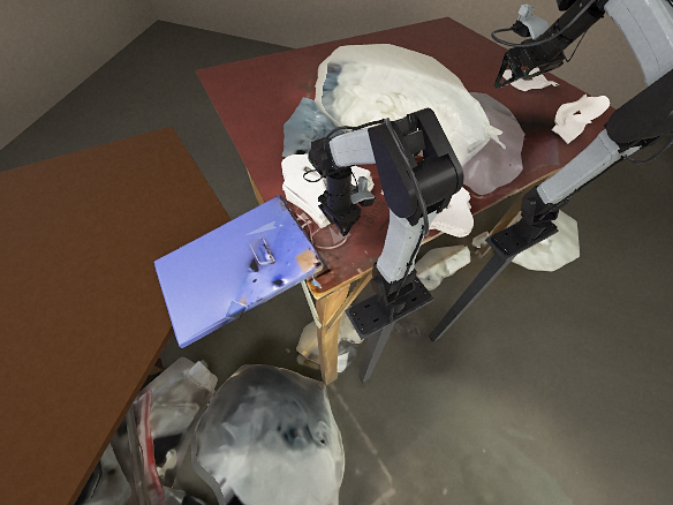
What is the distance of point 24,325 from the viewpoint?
703mm

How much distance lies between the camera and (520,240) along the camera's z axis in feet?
2.603

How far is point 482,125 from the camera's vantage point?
2.974 ft

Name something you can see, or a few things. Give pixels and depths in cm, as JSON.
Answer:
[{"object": "white irregular sheet", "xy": [590, 110], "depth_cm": 109.4}, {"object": "light blue rectangular slab", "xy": [234, 265], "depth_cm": 76.1}, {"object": "grey plastic bag", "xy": [299, 450], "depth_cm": 103.9}]

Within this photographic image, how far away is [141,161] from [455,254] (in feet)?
5.072

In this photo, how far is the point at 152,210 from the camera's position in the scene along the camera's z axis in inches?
35.37

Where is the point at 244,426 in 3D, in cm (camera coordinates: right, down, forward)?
(-32.4, 62.0, 104.1)

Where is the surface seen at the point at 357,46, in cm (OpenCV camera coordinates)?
(9.4, -86.4, 122.1)

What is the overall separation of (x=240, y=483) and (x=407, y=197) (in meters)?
1.161

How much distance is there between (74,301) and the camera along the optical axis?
2.413 feet

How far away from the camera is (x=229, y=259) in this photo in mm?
771

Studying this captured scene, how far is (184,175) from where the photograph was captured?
982 mm

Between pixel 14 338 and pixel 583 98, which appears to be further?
pixel 583 98

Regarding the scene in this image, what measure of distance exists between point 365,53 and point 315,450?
151.7 centimetres

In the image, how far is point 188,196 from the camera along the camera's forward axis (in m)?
0.929

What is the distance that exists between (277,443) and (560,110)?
1.607 meters

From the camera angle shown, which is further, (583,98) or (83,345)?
(583,98)

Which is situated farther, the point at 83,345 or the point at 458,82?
the point at 458,82
